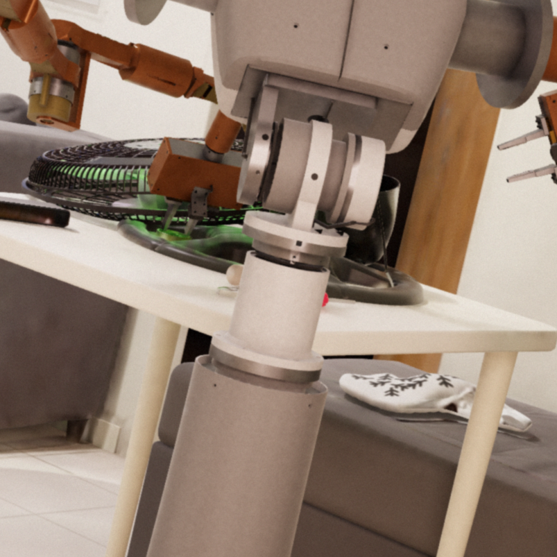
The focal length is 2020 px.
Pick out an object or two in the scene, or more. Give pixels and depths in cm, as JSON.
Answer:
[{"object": "black flat case", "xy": [6, 206], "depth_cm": 308.1}, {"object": "white printed cloth", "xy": [435, 388], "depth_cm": 390.3}, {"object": "round fan grille", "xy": [136, 149], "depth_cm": 341.6}, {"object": "fan guard", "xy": [129, 206], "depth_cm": 349.9}]

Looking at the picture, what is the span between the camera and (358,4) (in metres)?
2.371

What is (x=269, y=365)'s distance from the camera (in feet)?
7.635

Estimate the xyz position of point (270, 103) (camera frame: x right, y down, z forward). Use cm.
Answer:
(-0.9, -20.3, 233.5)

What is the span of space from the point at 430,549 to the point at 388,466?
0.166m

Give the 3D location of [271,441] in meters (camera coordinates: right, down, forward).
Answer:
(-0.008, 0.188, 2.330)

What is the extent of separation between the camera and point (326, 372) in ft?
13.643

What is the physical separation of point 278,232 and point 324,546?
1468 mm

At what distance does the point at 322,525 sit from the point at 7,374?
51.67 inches

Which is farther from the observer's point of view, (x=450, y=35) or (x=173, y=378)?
(x=173, y=378)

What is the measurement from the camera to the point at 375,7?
237.4cm

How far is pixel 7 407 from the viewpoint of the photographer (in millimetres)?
4785

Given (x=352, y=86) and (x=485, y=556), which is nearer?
(x=352, y=86)

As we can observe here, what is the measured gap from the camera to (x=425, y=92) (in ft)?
7.741

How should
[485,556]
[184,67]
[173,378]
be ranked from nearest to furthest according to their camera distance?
[184,67], [485,556], [173,378]

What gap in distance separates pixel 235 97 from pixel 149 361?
1.400 metres

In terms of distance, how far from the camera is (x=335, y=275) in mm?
3247

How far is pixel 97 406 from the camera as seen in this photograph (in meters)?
5.074
